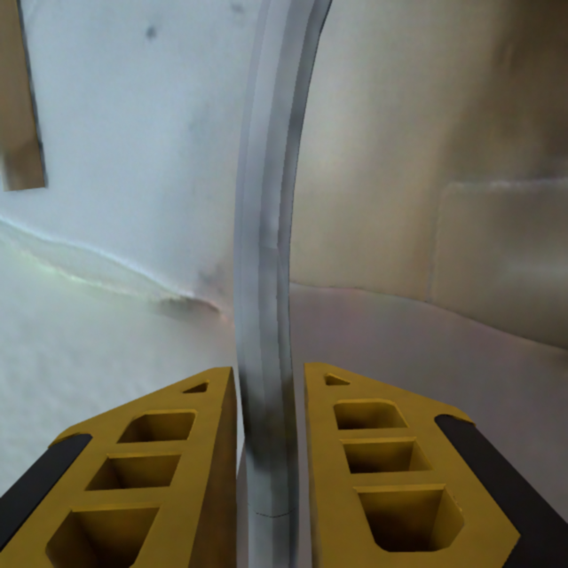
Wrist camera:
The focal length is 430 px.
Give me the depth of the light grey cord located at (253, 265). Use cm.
8.7cm.
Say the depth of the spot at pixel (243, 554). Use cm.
19.0cm.
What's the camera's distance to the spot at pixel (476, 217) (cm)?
14.3cm.
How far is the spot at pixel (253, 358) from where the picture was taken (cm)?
9.0cm.
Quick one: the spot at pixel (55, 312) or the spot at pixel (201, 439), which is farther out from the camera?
The spot at pixel (55, 312).
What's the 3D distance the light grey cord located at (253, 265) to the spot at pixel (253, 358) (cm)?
2.0cm.
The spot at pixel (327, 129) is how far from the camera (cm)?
15.1cm.
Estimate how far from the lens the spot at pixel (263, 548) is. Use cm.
9.6cm.
